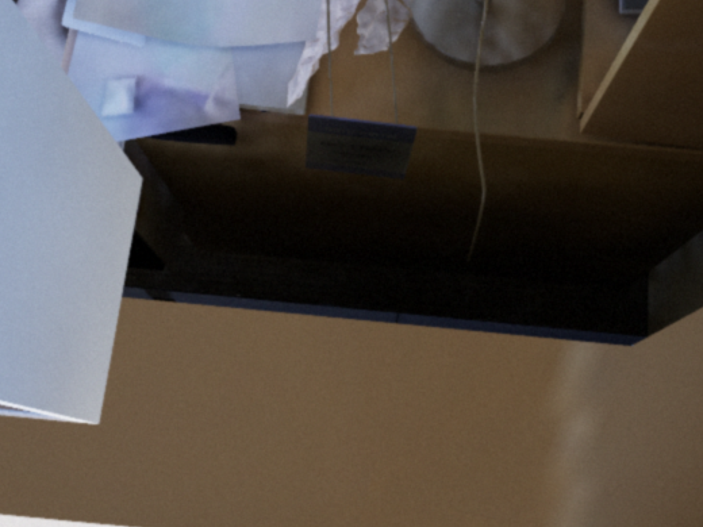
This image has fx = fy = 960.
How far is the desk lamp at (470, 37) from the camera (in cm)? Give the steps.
Physical size ≈ 14.9 cm
Opposite edges: (419, 39), (555, 36)
Size in the image = √((555 - 419)² + (39 - 36)²) = 136 px
Distance = focal length · physical size / size in the image = 960 · 14.9 / 136 = 105.2 cm
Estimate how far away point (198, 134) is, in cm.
112.2
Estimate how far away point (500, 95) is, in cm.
104.5
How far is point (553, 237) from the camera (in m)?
1.47
